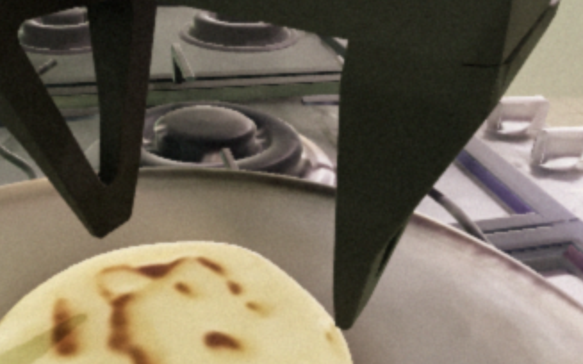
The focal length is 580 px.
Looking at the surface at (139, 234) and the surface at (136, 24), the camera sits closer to the surface at (136, 24).
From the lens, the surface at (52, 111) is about 137mm away.
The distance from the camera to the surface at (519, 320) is 202mm.
